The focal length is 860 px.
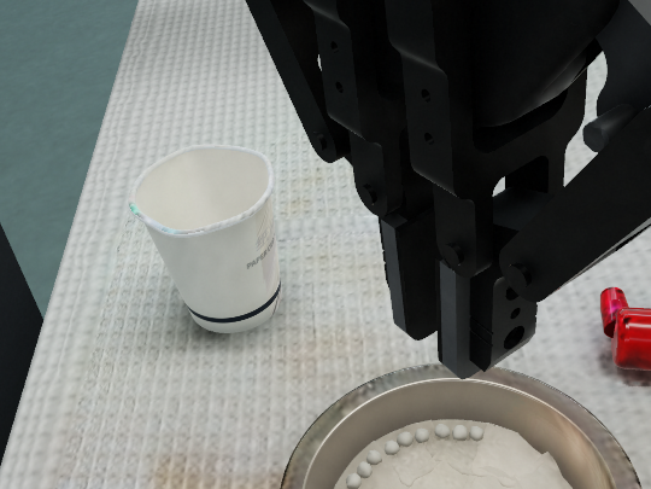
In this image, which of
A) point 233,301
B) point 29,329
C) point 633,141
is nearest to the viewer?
point 633,141

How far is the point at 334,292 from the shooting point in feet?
1.565

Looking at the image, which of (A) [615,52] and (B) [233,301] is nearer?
(A) [615,52]

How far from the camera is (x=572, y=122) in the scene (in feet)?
0.558

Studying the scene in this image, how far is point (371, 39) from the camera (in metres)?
0.166

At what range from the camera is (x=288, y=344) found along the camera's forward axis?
450 mm

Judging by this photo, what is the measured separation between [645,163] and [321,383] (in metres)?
0.318

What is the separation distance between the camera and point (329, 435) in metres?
0.358

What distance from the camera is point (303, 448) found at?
0.353 m

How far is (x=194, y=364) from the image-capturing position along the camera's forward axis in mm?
447

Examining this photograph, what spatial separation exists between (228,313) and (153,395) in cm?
5.7

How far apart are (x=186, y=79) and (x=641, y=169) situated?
1.964ft

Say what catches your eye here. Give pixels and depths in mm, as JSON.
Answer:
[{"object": "white paper cup", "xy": [218, 228], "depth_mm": 403}, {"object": "metal bowl", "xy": [520, 403], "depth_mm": 367}]

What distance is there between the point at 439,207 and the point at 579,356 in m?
0.275

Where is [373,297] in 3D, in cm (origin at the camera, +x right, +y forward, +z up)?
(2.6, 47.1, -2.9)

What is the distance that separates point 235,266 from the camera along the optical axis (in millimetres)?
427

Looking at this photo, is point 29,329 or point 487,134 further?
point 29,329

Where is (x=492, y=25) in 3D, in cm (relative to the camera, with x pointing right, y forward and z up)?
(2.6, 13.8, 3.5)
